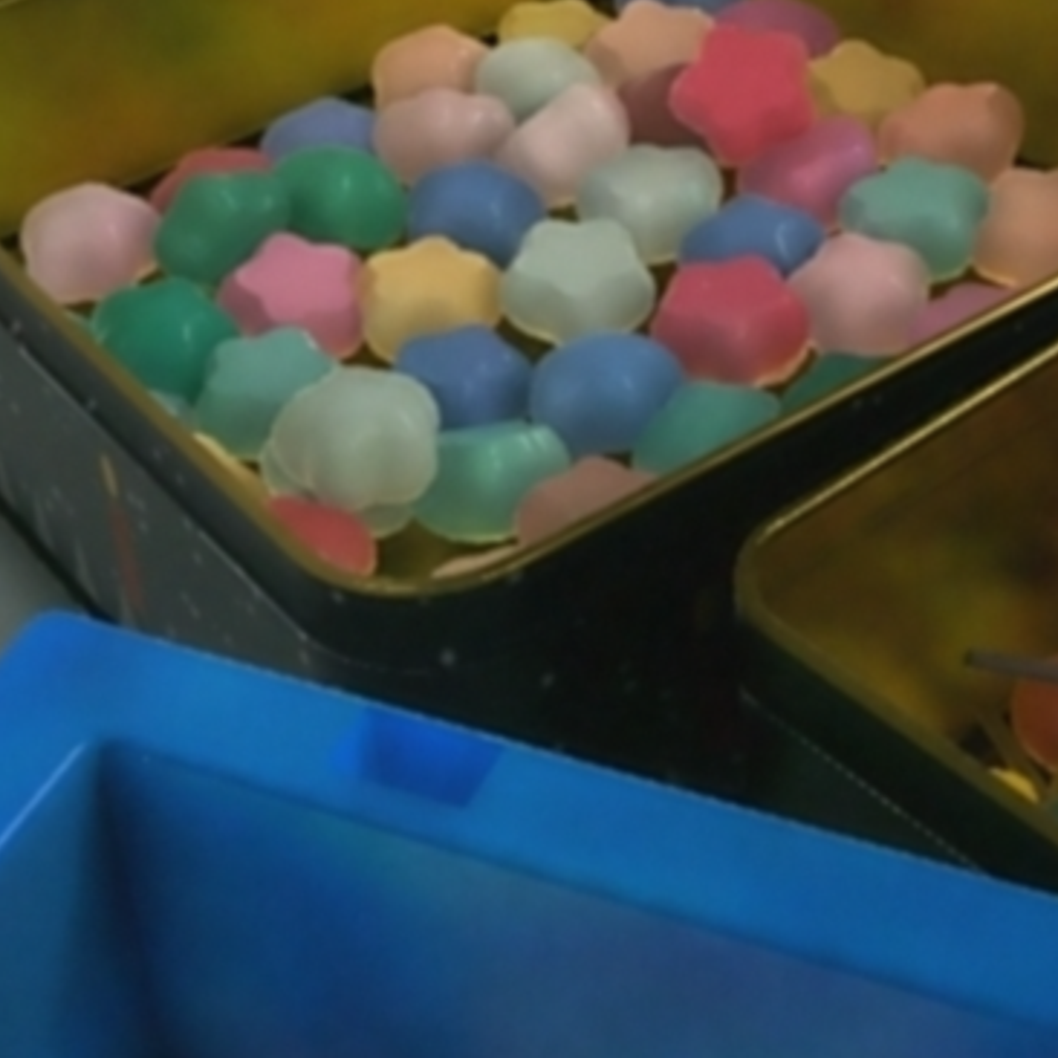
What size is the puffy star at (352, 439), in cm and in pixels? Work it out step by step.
True span ≈ 2.3 cm
Opposite edges: (271, 439), (436, 439)
Span in pixels = 436 - 271 = 165 px
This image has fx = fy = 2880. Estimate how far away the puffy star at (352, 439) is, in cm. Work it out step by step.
Distance from the camera = focal length · true span / span in pixels = 2880 · 2.3 / 165 = 40.1 cm
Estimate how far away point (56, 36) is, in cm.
47.1
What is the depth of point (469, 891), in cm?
20.4
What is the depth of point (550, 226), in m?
0.435
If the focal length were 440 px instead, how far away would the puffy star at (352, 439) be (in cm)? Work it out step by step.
Distance from the camera = focal length · true span / span in pixels = 440 · 2.3 / 165 = 6.1 cm
